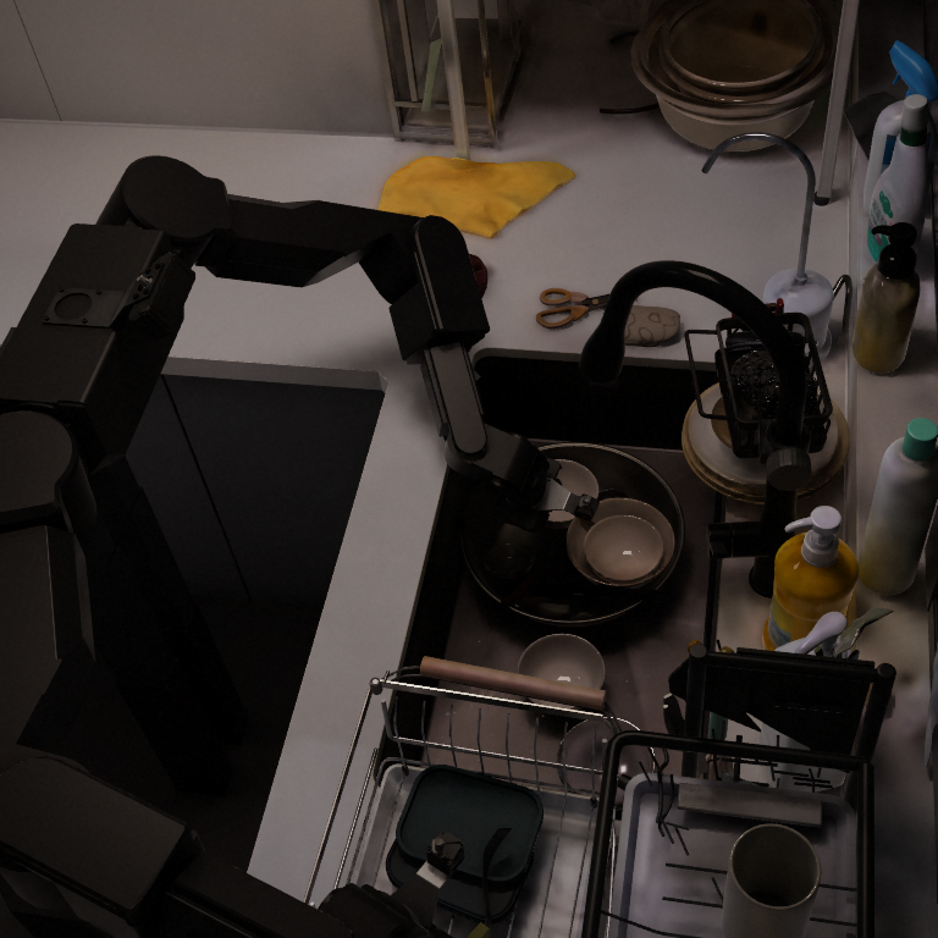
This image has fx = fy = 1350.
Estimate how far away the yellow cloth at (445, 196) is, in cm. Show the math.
Real span ~ 26.1 cm
Endpoints: (381, 194), (543, 201)
Span in pixels = sqrt((543 - 381)**2 + (201 - 194)**2) = 162 px
Depth = focal length * real span / span in pixels = 1350 * 26.1 / 162 = 217.5 cm
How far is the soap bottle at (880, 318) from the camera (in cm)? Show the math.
Real span ~ 6.6 cm
Endpoints: (857, 313), (912, 325)
Span in pixels = sqrt((912 - 857)**2 + (325 - 313)**2) = 56 px
Depth = focal length * real span / span in pixels = 1350 * 6.6 / 56 = 159.1 cm
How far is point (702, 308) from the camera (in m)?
1.943
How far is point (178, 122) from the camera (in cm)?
232.1
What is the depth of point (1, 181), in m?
2.280
